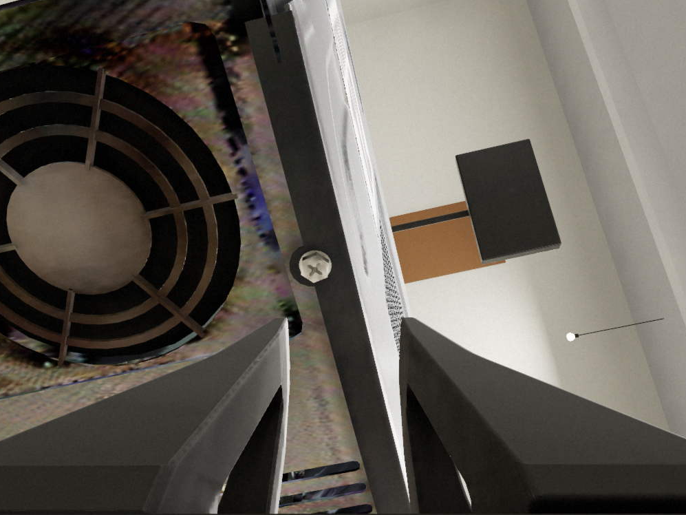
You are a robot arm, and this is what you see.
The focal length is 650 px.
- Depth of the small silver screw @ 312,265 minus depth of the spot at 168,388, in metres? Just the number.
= 0.077
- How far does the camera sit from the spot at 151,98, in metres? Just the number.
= 0.148
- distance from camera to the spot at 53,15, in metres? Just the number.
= 0.135
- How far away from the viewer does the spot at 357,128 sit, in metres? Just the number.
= 0.280
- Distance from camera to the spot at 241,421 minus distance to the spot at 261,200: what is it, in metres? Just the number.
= -0.072
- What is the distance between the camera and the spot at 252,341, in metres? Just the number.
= 0.104
